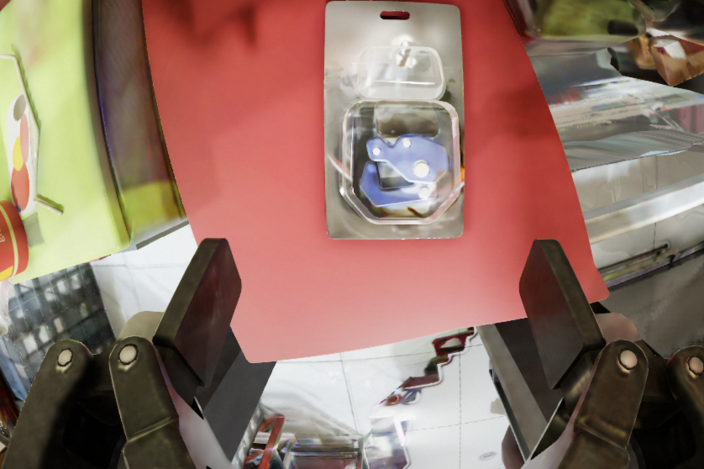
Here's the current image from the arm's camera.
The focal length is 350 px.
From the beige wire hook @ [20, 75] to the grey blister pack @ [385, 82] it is 24.0 centimeters.
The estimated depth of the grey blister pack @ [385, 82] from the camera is 16.6 centimeters.
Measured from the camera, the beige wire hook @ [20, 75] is 13.1 centimeters away.
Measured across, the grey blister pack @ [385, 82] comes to 7.7 centimeters.
